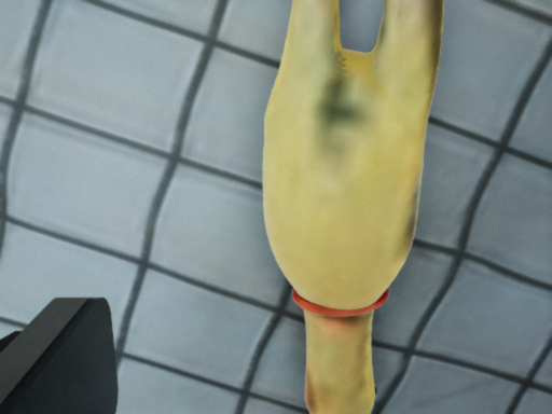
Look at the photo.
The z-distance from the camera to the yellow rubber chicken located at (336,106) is 11.5 cm.
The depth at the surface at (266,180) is 12.9 cm.
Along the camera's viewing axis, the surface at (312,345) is 15.5 cm out.
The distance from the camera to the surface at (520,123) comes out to 15.2 cm.
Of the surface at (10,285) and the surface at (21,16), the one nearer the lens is the surface at (21,16).
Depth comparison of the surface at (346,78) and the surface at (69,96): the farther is the surface at (69,96).
